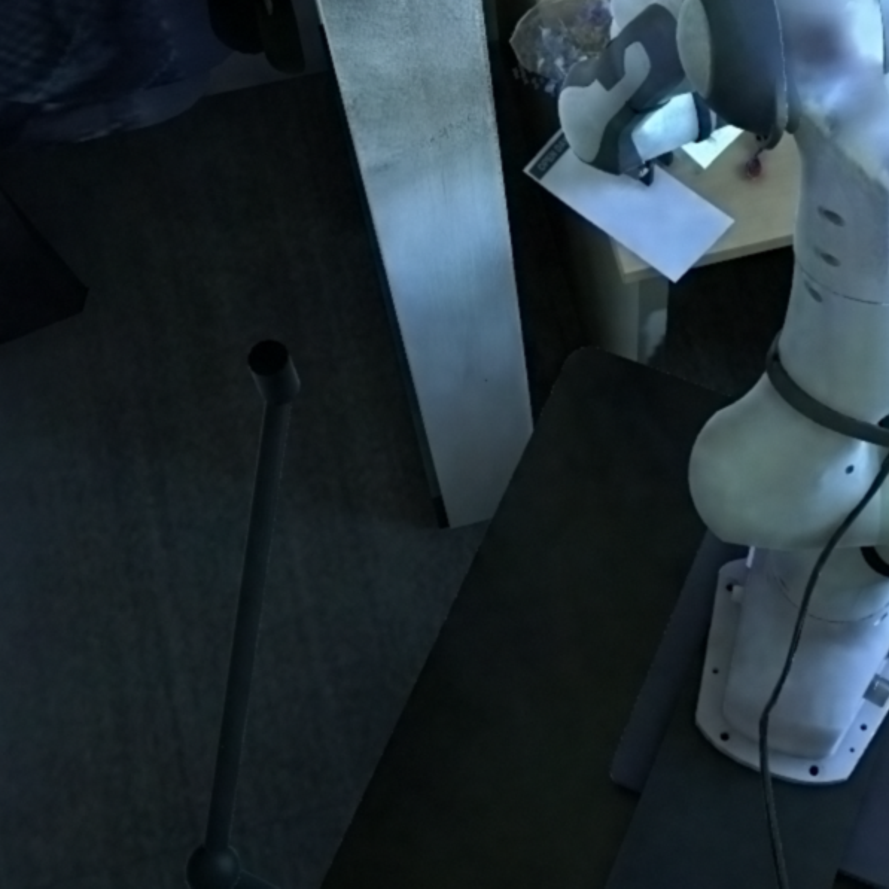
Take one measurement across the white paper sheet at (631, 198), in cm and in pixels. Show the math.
Actual size ≈ 19.9 cm
Edge pixels: (550, 140), (704, 251)
Size in the image = √((704 - 550)² + (251 - 140)²) = 190 px
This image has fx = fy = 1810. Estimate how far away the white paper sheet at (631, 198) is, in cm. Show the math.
Depth = focal length × actual size / size in the image = 1810 × 19.9 / 190 = 189.6 cm
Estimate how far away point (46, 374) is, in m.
2.51
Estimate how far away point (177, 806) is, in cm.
225.6
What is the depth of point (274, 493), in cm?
126.0
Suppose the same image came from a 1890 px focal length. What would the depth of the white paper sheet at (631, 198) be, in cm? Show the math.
Depth = focal length × actual size / size in the image = 1890 × 19.9 / 190 = 198.0 cm
